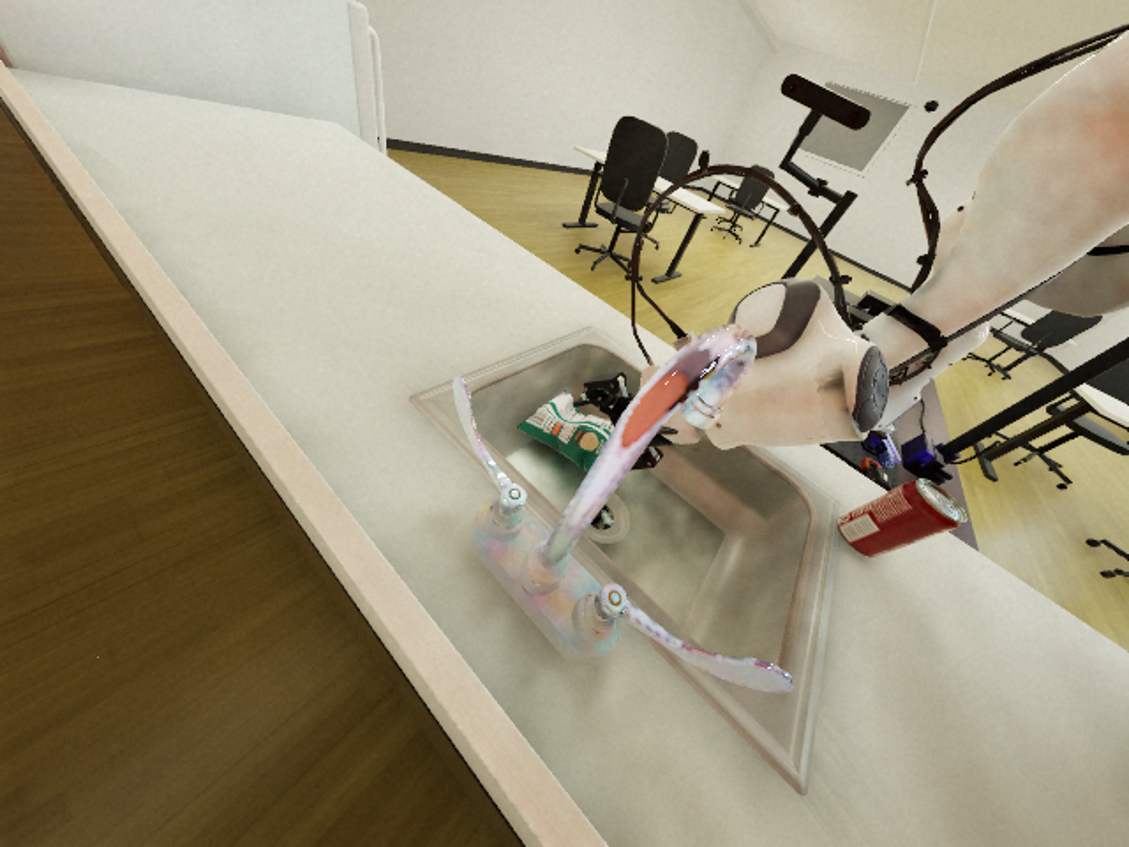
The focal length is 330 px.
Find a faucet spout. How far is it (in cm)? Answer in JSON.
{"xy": [690, 374], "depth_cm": 13.2}
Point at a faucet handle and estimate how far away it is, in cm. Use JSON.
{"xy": [616, 602], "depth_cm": 22.6}
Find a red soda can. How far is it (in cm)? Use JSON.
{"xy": [939, 510], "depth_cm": 34.8}
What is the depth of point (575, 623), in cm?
24.5
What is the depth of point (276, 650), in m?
0.83
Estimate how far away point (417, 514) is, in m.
0.29
